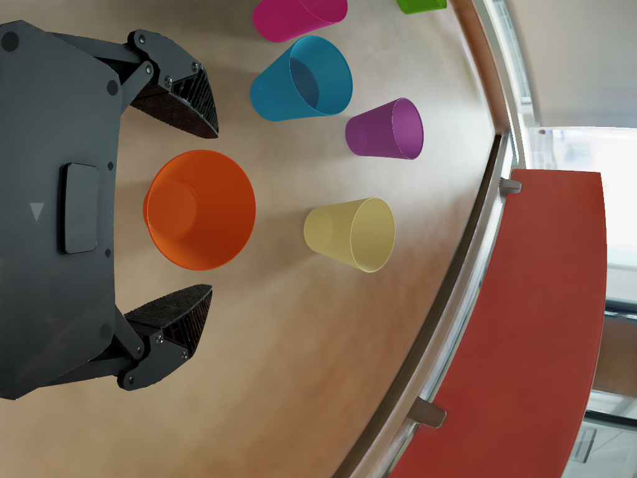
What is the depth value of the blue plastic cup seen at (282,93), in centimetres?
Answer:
Around 23.5 cm.
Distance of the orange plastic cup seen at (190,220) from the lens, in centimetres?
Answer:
Around 25.6 cm.
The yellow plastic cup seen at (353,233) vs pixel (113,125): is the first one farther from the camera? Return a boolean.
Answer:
True
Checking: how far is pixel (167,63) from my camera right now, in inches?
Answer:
Around 3.9 in.
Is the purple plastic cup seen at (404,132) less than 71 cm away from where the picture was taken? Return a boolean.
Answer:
True
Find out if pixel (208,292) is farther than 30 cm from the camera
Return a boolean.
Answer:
False
